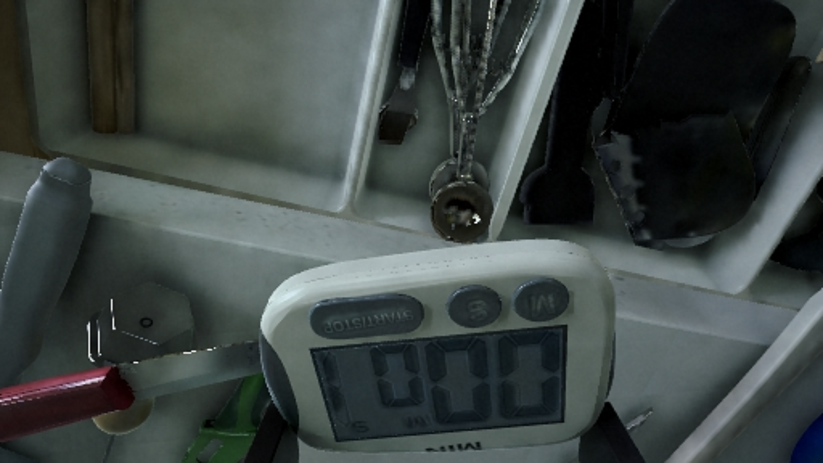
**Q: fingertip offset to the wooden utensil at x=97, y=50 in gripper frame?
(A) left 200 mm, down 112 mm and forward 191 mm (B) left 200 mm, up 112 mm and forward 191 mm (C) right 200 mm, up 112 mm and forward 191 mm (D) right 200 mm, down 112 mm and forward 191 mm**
B

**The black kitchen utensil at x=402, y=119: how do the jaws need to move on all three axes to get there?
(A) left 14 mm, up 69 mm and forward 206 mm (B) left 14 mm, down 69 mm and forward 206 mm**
A

